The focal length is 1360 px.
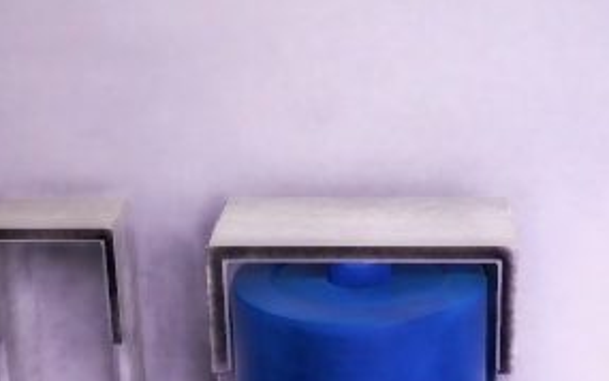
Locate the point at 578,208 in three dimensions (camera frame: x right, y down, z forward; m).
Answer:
(0.038, 0.002, 0.187)

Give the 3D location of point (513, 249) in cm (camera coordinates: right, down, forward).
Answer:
(2.6, 0.7, 16.9)

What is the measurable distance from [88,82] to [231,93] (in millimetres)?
19

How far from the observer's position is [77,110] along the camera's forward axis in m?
0.189

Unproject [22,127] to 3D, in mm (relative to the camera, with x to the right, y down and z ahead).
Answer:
(-38, -9, 190)

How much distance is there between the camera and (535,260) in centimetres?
19.0

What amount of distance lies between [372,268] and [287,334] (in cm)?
1.5

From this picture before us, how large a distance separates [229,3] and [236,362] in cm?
4.7

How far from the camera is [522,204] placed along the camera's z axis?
188 mm

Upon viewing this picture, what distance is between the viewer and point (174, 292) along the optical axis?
0.643 ft

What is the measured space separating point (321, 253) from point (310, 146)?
2.2 centimetres

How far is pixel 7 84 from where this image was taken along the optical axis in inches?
7.43

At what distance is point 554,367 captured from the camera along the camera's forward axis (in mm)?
195

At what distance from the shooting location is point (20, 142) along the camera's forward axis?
0.627 ft

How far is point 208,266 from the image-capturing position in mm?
173

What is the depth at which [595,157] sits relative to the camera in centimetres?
18.5
